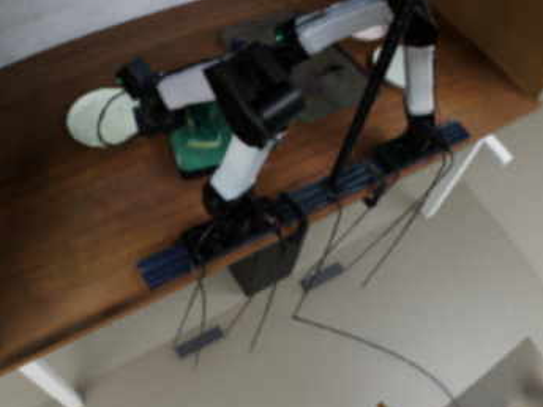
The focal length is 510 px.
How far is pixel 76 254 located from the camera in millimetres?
968

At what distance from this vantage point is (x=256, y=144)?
680mm

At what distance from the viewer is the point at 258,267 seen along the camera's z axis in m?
1.56

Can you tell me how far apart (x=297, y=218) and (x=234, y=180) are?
0.28 metres

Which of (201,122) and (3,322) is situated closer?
(3,322)

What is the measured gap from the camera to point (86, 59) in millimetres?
1282

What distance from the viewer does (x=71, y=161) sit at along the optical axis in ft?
3.58

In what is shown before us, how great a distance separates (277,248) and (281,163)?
436 mm

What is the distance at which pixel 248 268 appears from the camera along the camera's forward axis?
1600 mm

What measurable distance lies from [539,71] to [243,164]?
1.08m

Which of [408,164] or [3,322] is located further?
[408,164]

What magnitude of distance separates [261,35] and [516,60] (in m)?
0.78

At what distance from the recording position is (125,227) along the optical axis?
1.02m

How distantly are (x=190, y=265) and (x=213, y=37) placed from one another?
0.72 metres

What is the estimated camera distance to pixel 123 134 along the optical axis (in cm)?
114.4

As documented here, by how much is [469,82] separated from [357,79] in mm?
365

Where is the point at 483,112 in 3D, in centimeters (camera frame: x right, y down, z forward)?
(60.3, -26.4, 135.8)

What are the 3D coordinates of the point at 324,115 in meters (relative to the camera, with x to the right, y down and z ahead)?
(0.130, -0.214, 1.234)

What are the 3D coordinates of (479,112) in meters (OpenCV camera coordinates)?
(0.586, -0.262, 1.355)

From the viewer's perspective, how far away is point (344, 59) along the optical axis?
1388 mm
